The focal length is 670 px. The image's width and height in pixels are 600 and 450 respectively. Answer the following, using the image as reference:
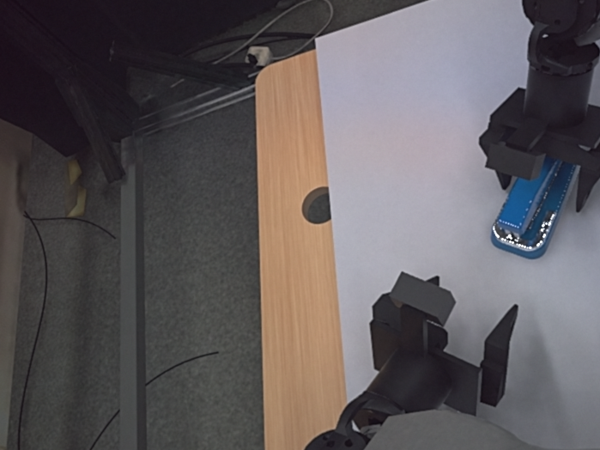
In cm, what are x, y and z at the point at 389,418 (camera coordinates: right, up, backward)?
(6.4, -13.8, -47.5)

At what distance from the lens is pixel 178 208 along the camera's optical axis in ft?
5.751

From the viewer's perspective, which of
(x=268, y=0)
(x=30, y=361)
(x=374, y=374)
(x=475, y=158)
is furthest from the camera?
(x=268, y=0)

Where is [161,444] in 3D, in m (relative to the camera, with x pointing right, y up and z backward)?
(-0.304, -0.484, -1.495)

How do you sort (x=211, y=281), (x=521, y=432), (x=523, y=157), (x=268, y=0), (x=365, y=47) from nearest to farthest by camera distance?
(x=523, y=157)
(x=521, y=432)
(x=365, y=47)
(x=211, y=281)
(x=268, y=0)

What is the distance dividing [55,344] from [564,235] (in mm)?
1419

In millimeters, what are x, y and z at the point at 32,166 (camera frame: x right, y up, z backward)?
(-807, 178, -2055)

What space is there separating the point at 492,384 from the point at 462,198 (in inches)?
9.51

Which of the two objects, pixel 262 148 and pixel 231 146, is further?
pixel 231 146

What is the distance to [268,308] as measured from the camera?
0.796 meters

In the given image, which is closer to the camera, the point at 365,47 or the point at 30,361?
the point at 365,47

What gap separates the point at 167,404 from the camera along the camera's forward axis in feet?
5.021

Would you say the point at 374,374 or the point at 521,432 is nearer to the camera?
the point at 521,432

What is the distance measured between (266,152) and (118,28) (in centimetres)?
123.6

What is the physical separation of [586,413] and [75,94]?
147.0cm

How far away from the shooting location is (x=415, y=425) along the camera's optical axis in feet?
1.428

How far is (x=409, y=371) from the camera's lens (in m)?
0.534

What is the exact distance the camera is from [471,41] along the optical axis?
80.9 centimetres

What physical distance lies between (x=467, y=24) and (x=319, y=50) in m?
0.198

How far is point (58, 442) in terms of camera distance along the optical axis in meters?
1.609

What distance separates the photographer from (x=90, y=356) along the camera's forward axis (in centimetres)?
167.3

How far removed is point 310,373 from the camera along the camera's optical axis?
0.742 metres

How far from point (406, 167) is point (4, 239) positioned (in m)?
1.441
